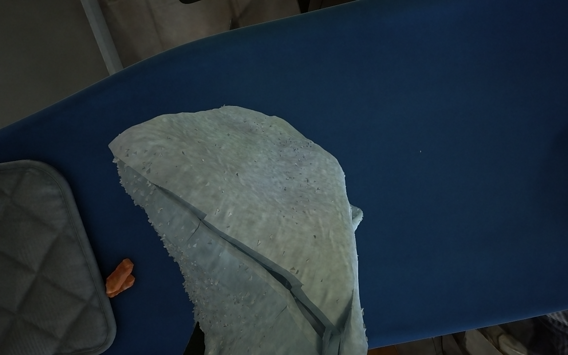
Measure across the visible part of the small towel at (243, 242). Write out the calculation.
Actual size ≈ 7.1 cm
Opposite edges: (182, 273), (346, 193)
Size in the image = √((346 - 182)² + (273 - 193)²) = 182 px
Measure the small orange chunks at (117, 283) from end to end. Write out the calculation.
Actual size ≈ 3.8 cm
Opposite edges: (107, 295), (133, 266)
Size in the image = √((133 - 107)² + (295 - 266)²) = 39 px
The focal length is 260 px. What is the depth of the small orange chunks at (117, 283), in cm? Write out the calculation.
Depth = focal length × actual size / size in the image = 260 × 3.8 / 39 = 25.3 cm
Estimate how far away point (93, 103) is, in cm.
23.8
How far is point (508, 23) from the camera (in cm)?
22.7
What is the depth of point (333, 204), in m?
0.103
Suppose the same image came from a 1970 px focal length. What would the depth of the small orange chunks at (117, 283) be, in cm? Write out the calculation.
Depth = focal length × actual size / size in the image = 1970 × 3.8 / 39 = 191.9 cm
